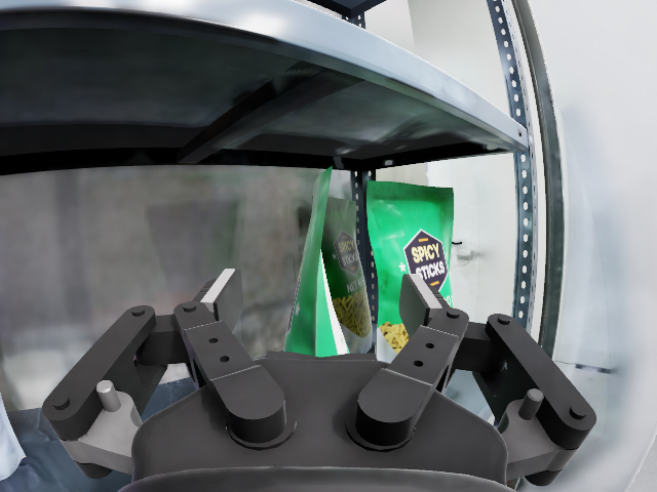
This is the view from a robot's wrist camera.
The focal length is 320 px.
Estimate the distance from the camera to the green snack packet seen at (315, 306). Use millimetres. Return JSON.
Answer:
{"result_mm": 193}
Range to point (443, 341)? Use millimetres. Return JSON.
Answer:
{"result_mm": 82}
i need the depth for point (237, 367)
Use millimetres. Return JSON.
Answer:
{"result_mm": 70}
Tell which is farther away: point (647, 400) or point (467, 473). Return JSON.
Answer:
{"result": "point (647, 400)"}
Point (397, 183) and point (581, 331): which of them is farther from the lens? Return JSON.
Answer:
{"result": "point (581, 331)"}
